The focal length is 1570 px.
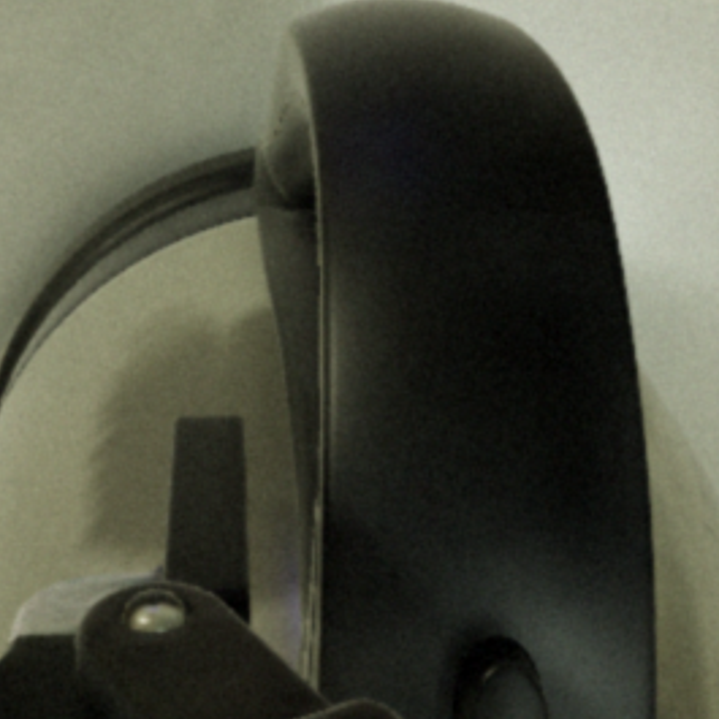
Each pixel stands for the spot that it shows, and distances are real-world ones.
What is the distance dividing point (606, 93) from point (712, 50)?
0.088ft

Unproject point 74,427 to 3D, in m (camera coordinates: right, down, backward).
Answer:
(-0.050, 0.012, -0.276)

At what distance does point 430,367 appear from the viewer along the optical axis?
163 millimetres

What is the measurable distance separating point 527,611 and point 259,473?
0.084 meters

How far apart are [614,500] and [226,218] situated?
17.6 cm

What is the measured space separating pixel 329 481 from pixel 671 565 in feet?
0.329

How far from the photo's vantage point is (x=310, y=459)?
232 millimetres

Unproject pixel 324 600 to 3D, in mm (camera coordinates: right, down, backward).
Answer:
(-4, 25, -164)

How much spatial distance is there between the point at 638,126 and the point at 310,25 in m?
0.186

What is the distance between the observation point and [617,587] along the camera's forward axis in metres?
0.166

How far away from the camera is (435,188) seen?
16.8 centimetres

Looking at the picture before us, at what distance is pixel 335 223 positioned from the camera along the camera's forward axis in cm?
16.7

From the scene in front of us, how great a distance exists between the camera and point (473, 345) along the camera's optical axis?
0.163m

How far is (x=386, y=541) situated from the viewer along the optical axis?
162 mm

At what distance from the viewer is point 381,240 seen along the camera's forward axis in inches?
6.53

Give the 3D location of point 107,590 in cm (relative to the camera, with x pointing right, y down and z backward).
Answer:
(-2.1, 1.9, -13.3)

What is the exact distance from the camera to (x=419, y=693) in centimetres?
16.6

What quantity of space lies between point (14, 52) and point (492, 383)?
221 millimetres
